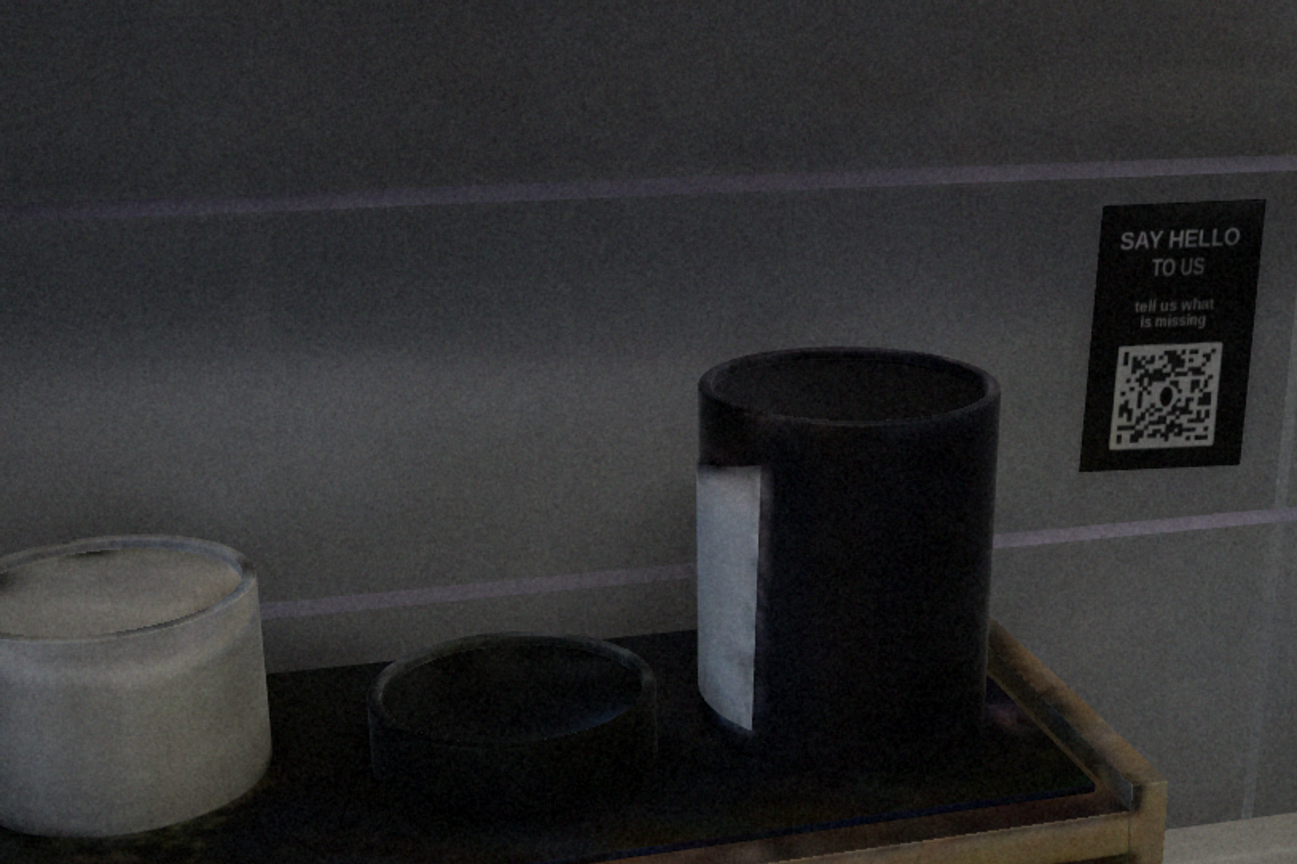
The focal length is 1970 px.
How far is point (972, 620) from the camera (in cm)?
44.5
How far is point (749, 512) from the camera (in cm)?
42.7
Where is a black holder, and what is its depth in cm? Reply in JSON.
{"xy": [827, 676], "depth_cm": 43.3}
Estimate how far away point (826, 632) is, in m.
0.429
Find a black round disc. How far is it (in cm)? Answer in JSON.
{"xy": [453, 721], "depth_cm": 43.2}
